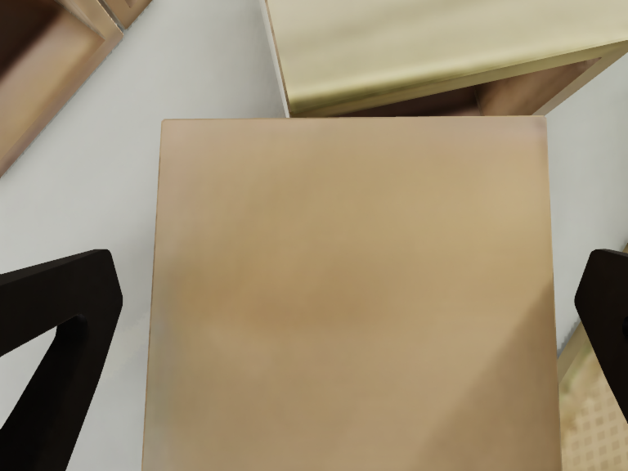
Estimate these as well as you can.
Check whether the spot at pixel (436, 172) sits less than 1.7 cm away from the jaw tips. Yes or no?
no

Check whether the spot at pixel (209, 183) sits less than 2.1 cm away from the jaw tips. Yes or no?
no

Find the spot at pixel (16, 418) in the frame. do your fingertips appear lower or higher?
higher

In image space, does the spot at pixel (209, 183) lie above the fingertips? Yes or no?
yes

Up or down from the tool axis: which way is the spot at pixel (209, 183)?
up

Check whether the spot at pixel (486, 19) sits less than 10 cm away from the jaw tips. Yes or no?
yes

